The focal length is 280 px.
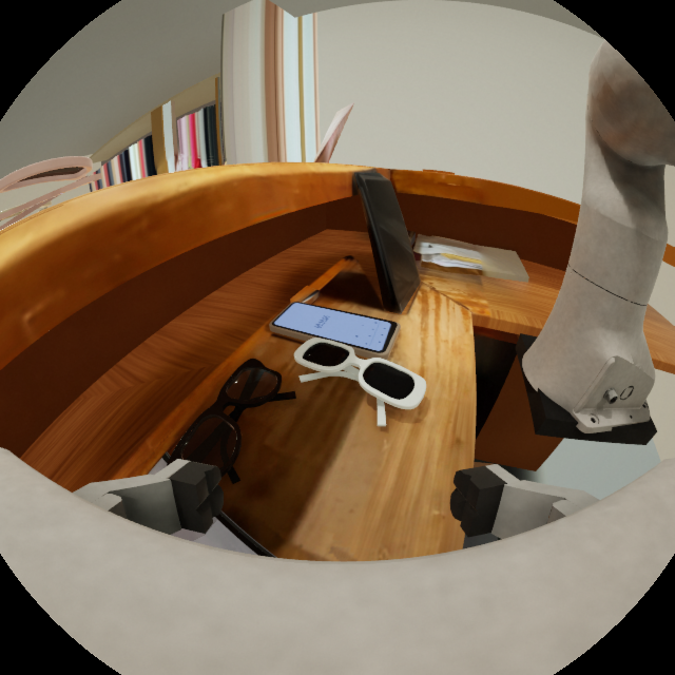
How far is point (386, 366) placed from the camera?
295 millimetres

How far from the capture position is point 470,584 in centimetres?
2.1

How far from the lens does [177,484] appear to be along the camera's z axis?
6.0 cm

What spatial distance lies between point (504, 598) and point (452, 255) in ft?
2.417

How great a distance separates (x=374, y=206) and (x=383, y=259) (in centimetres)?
9.2

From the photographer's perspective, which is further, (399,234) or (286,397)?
(399,234)

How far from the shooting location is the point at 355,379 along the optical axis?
31.6cm

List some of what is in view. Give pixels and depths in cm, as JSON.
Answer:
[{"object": "black rectangular panel", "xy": [396, 239], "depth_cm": 46.9}, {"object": "white rectangular sunglasses", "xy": [409, 384], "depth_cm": 27.7}, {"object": "papers", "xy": [459, 253], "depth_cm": 66.6}, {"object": "black cat eye sunglasses", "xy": [258, 384], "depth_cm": 27.8}, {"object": "pink cat eye sunglasses", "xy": [79, 171], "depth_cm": 10.3}]

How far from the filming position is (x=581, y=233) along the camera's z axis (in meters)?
0.188

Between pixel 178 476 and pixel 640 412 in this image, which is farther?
pixel 640 412

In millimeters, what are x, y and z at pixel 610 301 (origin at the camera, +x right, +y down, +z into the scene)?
(259, -35, 169)

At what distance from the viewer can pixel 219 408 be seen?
0.242 metres

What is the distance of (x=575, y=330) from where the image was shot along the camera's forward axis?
21.2 cm

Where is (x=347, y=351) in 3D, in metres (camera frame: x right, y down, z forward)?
(0.012, 0.016, 0.318)

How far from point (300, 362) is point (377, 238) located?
0.731 feet

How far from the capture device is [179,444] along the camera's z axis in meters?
0.208

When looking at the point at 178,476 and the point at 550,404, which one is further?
the point at 550,404

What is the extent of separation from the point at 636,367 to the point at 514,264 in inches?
22.43
